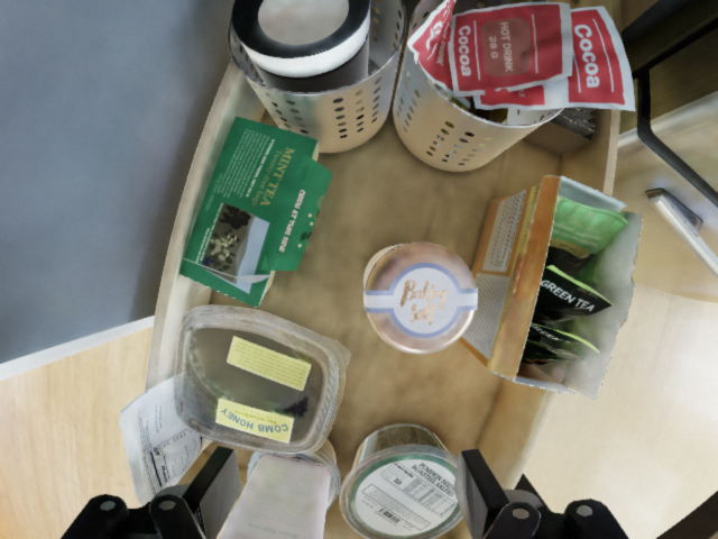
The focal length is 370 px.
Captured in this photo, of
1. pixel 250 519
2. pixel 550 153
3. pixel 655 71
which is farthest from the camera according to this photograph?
pixel 550 153

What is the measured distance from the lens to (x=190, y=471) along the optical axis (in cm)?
31.0

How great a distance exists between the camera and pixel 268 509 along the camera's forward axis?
20.5cm

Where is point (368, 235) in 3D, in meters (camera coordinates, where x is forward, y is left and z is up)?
(0.337, -0.009, 0.032)

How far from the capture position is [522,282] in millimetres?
219

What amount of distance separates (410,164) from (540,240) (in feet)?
0.53

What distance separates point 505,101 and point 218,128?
0.20 metres

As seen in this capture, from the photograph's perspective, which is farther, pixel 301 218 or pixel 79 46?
pixel 301 218

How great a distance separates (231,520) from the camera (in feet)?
0.61

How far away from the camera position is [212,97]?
27.8 cm

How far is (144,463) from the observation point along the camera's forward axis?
22.7cm

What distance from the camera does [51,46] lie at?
103 mm

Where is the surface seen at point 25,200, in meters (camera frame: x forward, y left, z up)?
(0.124, 0.164, 0.034)

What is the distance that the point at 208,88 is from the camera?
0.26 m

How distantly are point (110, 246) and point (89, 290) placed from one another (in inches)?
1.33

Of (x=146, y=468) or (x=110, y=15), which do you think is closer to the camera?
(x=110, y=15)

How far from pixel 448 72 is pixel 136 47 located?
0.20 meters
